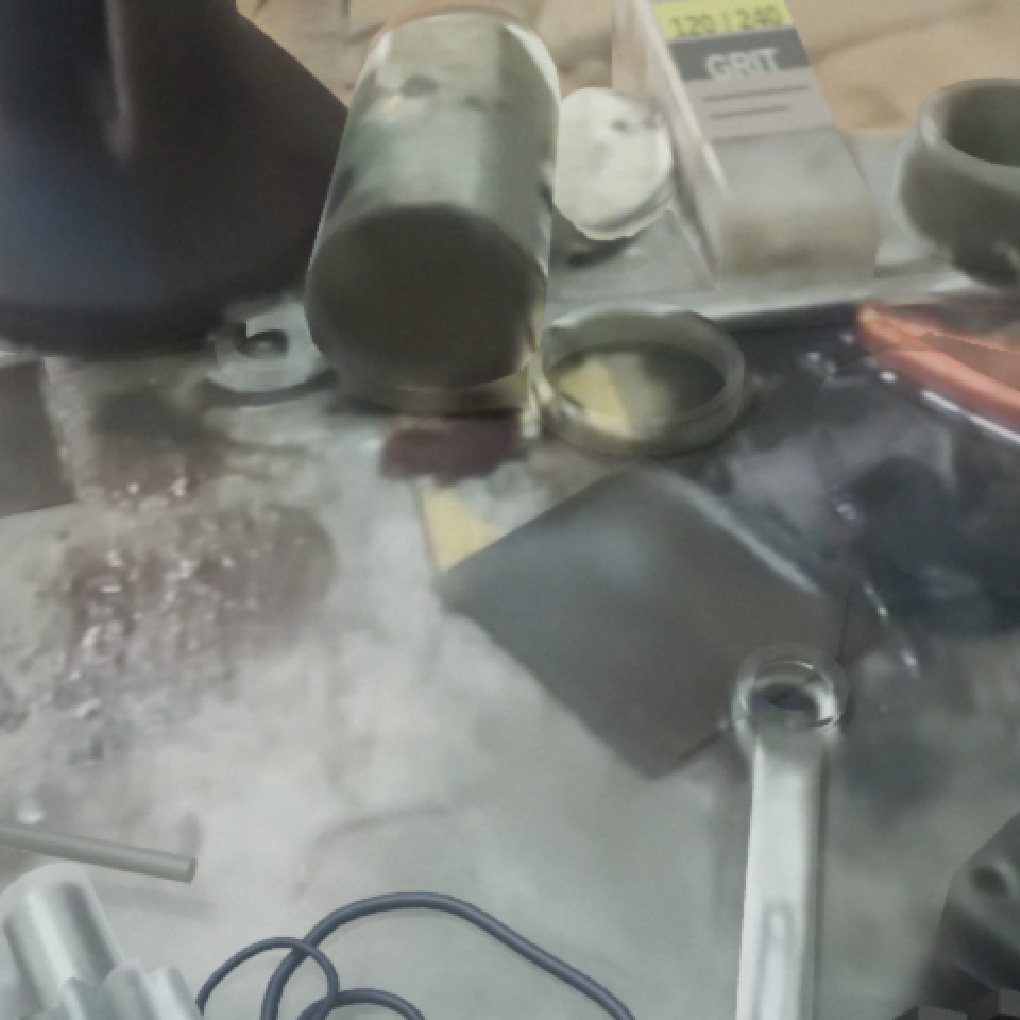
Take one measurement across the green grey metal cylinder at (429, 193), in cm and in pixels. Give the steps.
Actual size ≈ 6.9 cm
Edge pixels: (329, 186), (552, 203)
Size in pixels = √((552 - 329)² + (203 - 186)²) = 224 px
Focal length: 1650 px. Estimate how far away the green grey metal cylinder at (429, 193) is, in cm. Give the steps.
Distance = focal length · actual size / size in pixels = 1650 · 6.9 / 224 = 50.8 cm
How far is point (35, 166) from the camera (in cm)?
53.5
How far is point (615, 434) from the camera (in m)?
0.486
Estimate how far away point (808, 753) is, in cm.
39.1
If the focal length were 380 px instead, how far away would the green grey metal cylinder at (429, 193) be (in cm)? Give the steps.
Distance = focal length · actual size / size in pixels = 380 · 6.9 / 224 = 11.7 cm
